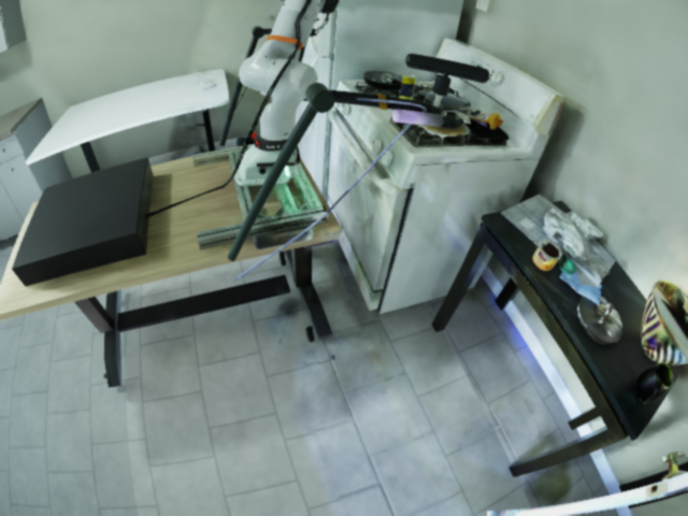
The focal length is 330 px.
(1) Between the crumpled checked dish towel at (563,226) and the round lid at (596,326), what's closest to the camera?
Solution: The round lid
(2) I'd like the distance from the camera to the grey placemat at (527,211).
Solution: 113.2 cm
(3) The dark mug at (655,388) vs the blue cloth at (591,290), which is nearer the lens?
Solution: The dark mug
(4) Estimate depth: pixel (639,307).
Solution: 85.4 cm
(5) what is distance of pixel (466,195) to the camera
Solution: 118.6 cm
(6) In terms of distance from the camera, by what margin does pixel (269,261) exceed pixel (73,246)?
Solution: 110.9 cm
